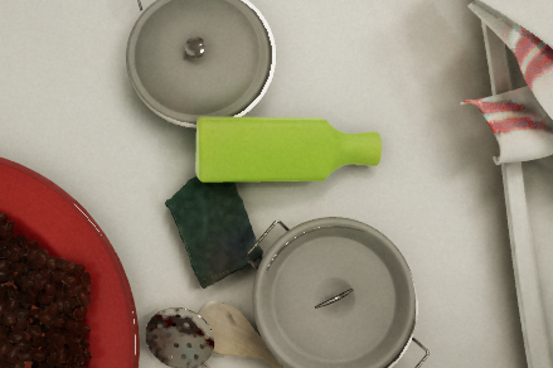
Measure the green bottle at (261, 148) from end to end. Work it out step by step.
Physical size ≈ 12.1 cm
Edges: (196, 148), (381, 148)
Apparent size = 381 - 196 = 185 px
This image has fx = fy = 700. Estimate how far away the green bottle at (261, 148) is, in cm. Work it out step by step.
Depth = focal length * physical size / apparent size = 700 * 12.1 / 185 = 45.8 cm
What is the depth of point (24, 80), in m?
0.489
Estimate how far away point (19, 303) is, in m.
0.455
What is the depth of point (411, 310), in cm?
42.5
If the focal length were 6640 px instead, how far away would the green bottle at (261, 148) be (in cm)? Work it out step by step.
Depth = focal length * physical size / apparent size = 6640 * 12.1 / 185 = 434.3 cm
